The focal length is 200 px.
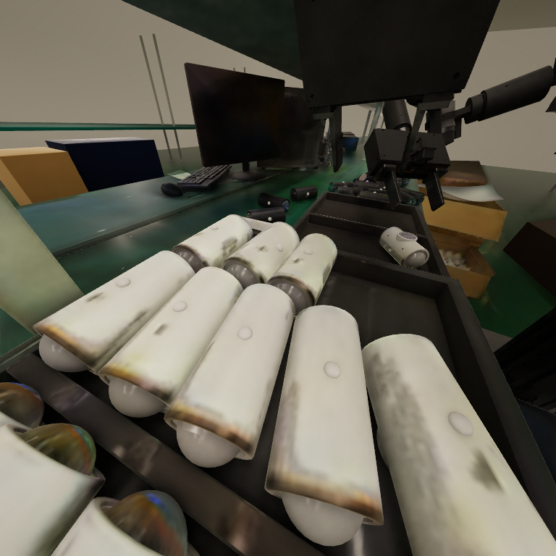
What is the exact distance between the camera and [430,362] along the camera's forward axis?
0.392 feet

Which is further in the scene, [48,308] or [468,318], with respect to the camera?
[468,318]

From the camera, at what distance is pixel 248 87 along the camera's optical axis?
83.3 cm

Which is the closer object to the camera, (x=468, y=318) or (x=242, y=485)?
(x=242, y=485)

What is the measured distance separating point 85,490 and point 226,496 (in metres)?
0.060

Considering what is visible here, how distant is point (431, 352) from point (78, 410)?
8.54 inches

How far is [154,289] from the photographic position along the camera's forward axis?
6.55 inches

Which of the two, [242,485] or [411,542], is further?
[242,485]

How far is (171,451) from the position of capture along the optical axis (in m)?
0.104

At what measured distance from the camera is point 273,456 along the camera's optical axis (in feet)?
0.313

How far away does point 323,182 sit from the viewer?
3.417 feet

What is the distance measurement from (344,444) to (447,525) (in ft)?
0.145

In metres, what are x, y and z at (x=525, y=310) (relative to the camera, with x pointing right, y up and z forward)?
(1.752, -0.228, 1.390)

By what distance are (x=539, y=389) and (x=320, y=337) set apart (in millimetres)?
785

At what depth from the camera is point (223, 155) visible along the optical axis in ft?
2.948

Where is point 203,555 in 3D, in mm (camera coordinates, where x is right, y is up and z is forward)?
(-36, -134, 95)

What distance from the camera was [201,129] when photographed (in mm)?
797
